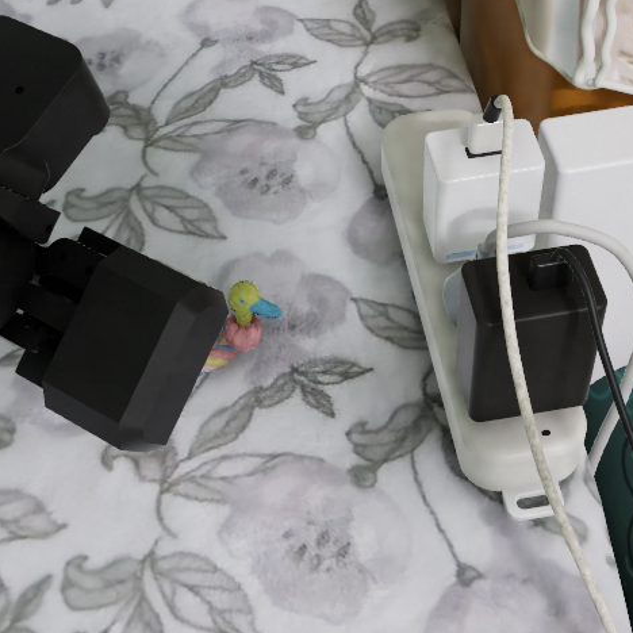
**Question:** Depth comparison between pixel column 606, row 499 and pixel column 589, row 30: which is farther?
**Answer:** Pixel column 606, row 499.

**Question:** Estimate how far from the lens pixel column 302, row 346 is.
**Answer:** 541mm.

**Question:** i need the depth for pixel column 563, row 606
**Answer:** 462mm.

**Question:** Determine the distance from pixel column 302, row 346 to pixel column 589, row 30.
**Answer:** 180mm.

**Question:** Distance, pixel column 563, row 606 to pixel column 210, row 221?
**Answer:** 246mm.

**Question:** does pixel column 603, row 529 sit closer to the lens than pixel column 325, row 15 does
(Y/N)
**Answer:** Y.

